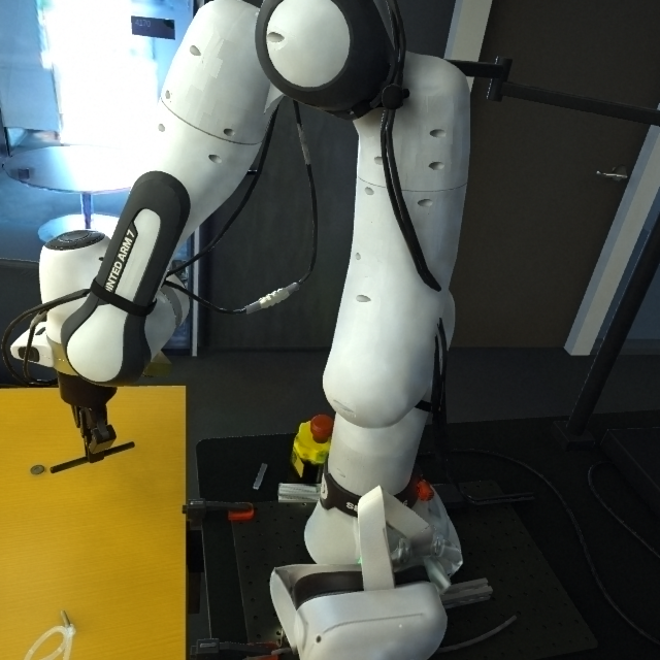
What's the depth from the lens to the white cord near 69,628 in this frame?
73.5cm

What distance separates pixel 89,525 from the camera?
88.0cm

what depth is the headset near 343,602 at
67.7cm

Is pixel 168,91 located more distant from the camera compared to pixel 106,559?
no

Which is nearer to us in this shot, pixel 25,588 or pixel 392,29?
pixel 392,29

